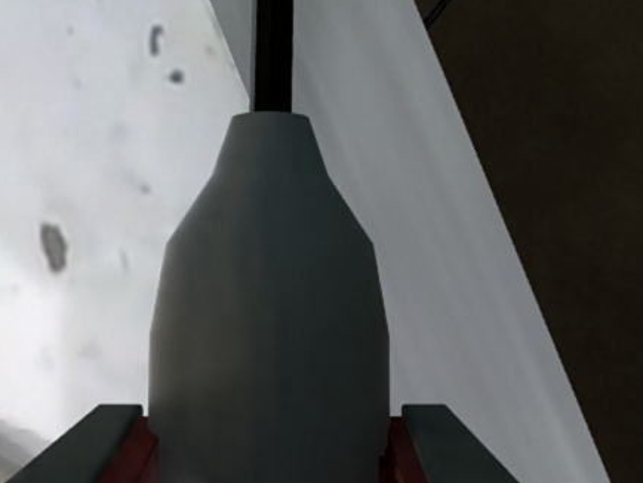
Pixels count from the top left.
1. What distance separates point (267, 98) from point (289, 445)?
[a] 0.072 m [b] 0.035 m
[b] 0.035 m
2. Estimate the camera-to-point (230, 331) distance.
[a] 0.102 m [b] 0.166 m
[a] 0.102 m
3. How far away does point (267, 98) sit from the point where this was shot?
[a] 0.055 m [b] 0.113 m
[b] 0.113 m
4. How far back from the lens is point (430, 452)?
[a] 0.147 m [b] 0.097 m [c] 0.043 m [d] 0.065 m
[b] 0.097 m
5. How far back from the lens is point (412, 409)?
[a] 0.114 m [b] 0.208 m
[a] 0.114 m
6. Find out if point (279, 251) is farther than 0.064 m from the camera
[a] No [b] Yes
[b] Yes
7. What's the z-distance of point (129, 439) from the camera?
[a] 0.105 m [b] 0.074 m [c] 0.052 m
[a] 0.105 m
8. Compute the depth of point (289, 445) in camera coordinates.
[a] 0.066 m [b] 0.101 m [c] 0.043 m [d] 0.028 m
[b] 0.101 m
